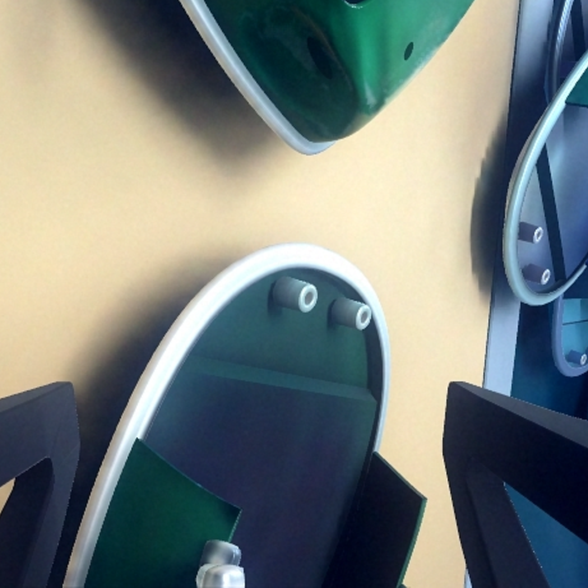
Query: Work out how far left or right point <348, 32> is from the claw. (in millimetres)
Result: Right 21 millimetres
Query: Give the straight-line distance between point <491, 294> and the tool tip. (in millimetres)
Result: 345 millimetres
Query: Does pointing the jaws straight at point <348, 32> require an upward or a downward shift in the gripper camera image?
Result: Up
